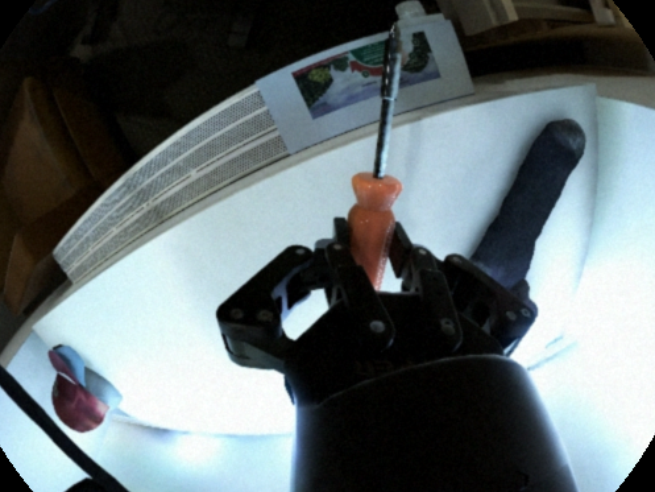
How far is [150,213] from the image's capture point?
1.322 feet

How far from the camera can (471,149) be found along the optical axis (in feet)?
0.650

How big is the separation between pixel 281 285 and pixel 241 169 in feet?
1.045

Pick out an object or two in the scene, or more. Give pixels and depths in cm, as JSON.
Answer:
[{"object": "red screwdriver", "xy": [385, 190], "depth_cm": 13.6}]

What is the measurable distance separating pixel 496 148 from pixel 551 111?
87mm

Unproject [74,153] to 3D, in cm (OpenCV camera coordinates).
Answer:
(-86.0, -31.8, 55.2)

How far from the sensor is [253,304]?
0.089m

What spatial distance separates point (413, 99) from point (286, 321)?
0.344 metres

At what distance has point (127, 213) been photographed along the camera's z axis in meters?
0.400

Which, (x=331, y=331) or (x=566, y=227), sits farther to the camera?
(x=566, y=227)

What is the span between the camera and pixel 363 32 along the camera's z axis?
704 mm

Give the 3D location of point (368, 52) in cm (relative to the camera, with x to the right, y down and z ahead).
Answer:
(5.6, -26.4, 28.6)

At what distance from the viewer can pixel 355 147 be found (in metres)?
0.201

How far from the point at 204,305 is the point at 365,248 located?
228 millimetres

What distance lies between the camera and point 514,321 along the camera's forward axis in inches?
3.38

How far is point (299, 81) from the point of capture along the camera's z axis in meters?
0.307

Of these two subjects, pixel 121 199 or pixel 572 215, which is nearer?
pixel 572 215

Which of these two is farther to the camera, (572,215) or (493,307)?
(572,215)
